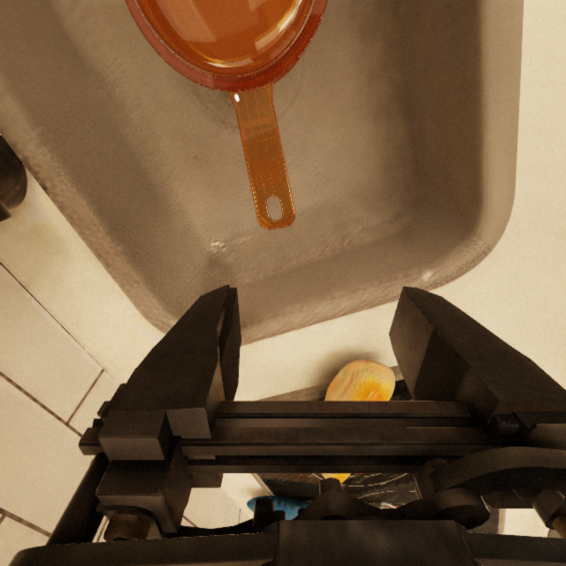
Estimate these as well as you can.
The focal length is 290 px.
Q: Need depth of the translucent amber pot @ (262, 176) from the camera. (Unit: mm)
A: The depth is 154 millimetres.
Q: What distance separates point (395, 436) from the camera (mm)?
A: Roughly 55 millimetres.
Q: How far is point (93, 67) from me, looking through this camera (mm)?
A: Roughly 143 millimetres.
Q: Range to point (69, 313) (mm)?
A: 153 millimetres, roughly.
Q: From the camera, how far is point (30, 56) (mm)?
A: Looks like 112 millimetres.
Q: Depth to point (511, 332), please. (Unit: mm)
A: Depth: 161 millimetres.
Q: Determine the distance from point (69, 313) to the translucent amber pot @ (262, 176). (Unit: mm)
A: Roughly 126 millimetres.
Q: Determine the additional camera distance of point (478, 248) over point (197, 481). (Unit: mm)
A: Close to 66 millimetres.
